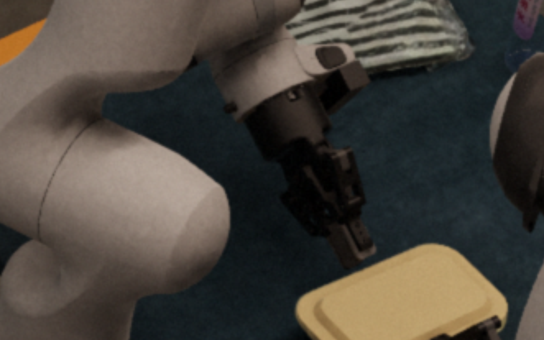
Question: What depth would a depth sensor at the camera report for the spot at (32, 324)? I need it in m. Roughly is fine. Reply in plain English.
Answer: The depth is 1.8 metres.

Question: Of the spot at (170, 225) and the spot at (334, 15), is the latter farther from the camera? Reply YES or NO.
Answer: YES

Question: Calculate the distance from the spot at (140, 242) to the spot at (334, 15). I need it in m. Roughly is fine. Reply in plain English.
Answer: It comes to 0.8 metres.

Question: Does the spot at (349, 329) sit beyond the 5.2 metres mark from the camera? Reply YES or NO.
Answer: NO

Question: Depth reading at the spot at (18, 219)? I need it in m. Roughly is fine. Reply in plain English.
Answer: Around 1.7 metres.

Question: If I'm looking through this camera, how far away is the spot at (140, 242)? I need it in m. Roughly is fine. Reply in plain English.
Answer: 1.7 metres from the camera.

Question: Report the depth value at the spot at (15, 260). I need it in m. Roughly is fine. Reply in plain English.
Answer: Approximately 1.8 metres.

